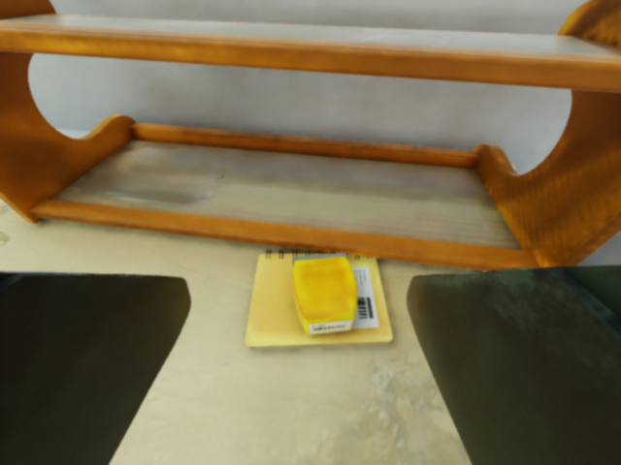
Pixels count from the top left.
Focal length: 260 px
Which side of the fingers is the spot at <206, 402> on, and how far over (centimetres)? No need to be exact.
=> Left: 6cm
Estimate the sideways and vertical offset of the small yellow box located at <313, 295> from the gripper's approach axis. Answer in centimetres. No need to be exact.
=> Right: 1cm and down: 8cm
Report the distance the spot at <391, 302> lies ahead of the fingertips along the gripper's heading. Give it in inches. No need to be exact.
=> Around 4in
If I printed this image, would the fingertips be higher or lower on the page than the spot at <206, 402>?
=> Higher
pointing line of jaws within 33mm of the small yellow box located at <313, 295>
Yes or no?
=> No
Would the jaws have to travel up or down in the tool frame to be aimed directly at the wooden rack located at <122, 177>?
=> Down
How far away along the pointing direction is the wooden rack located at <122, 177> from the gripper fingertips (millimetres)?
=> Around 230mm
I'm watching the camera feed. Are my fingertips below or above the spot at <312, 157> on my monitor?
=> Below
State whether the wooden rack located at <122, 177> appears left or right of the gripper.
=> Left
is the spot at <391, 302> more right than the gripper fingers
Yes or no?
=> Yes
